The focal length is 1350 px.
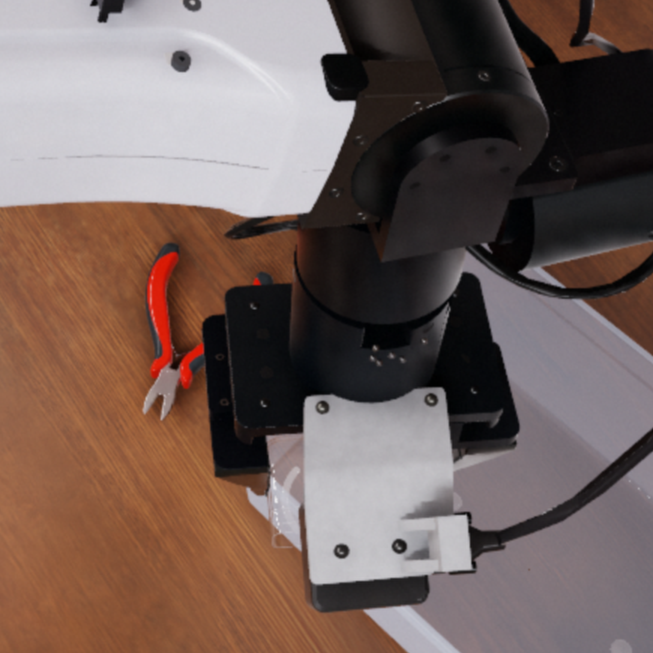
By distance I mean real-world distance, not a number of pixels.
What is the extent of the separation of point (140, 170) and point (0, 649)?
0.42 meters

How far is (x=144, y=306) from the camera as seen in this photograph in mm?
786

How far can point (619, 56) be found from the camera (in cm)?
43.8

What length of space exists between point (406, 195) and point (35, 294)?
459mm

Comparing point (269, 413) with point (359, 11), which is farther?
point (269, 413)

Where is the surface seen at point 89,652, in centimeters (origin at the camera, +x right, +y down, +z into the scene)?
(-12.2, 16.8, 68.9)

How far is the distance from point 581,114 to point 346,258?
0.284 ft

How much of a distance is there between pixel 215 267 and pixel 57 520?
178mm

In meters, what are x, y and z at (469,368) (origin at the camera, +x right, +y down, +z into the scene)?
(0.054, 0.016, 0.513)

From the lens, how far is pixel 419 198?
0.37 metres

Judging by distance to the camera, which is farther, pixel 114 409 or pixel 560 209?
pixel 114 409

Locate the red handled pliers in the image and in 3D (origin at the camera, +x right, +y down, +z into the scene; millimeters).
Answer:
[164, 371], at (-91, 25, 757)

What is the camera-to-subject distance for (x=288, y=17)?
13.35 inches

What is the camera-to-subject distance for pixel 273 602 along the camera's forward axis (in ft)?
2.32

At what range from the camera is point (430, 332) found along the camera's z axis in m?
0.47

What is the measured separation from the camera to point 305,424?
1.595 ft

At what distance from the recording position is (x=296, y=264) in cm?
46.7

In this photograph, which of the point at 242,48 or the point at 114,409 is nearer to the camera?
the point at 242,48
